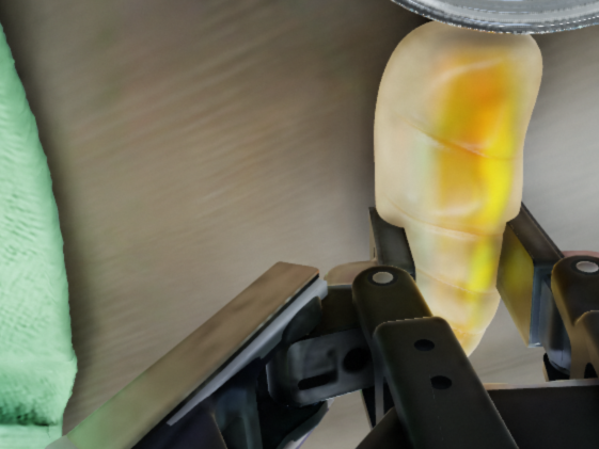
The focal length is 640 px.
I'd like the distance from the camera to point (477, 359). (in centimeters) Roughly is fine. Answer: 23 centimeters.
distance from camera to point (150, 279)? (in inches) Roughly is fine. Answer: 8 inches.
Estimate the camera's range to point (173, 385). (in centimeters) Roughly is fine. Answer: 9 centimeters.
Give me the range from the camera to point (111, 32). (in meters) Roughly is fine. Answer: 0.15 meters.
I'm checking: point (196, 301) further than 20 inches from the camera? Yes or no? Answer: No.
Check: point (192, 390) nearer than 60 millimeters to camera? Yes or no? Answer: No.
